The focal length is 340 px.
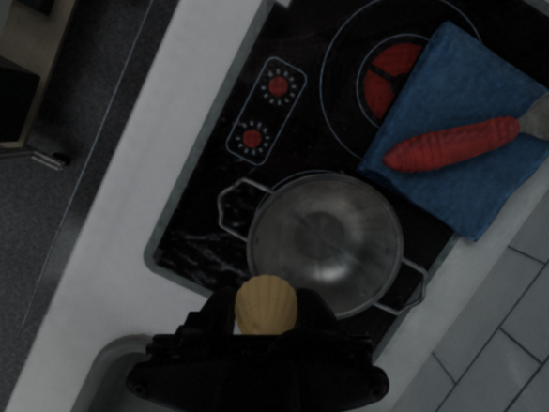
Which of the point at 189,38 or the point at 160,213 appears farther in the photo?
the point at 160,213

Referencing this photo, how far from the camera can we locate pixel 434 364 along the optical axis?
260 mm

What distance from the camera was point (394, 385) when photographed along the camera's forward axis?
10.81 inches

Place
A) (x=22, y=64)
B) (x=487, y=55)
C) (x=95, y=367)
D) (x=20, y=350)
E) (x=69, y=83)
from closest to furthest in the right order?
1. (x=487, y=55)
2. (x=95, y=367)
3. (x=22, y=64)
4. (x=69, y=83)
5. (x=20, y=350)

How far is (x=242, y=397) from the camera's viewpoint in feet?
0.362

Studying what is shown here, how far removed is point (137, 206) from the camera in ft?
0.795

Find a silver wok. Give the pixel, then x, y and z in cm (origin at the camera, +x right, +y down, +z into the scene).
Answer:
[364, 236], at (6.2, 2.1, 23.6)

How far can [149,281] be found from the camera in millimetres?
255

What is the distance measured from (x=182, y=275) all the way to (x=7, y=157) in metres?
0.709

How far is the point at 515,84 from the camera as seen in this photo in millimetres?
212

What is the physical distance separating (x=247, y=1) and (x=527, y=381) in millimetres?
276

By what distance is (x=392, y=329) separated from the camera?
259 millimetres

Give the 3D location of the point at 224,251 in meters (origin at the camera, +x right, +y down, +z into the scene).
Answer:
(-0.036, 0.032, 0.245)

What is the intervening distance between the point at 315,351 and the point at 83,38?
936 mm

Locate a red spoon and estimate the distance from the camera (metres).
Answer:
[476,141], 0.204 metres

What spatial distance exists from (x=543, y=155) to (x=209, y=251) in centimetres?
23.2

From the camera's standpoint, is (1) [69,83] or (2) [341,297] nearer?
(2) [341,297]

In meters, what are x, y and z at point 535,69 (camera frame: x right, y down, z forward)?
(0.167, -0.087, 0.218)

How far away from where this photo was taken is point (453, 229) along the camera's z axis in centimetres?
23.7
